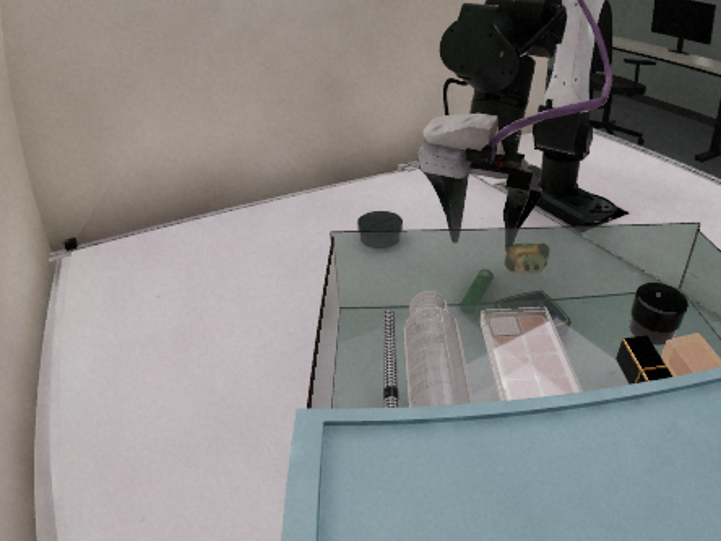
**What's the z-distance of the clear plastic bottle at pixel (x=439, y=366) from the camera? Give it in cm.**
29.1 centimetres.

**What's the camera depth reading for pixel (x=473, y=117)? Give it in cm.**
37.2 centimetres.

**Is pixel (x=416, y=23) farther from the camera than pixel (x=375, y=522), or is it the other way around?**
Pixel (x=416, y=23).

**Pixel (x=211, y=480) — depth? Give it in cm.**
36.7 centimetres.

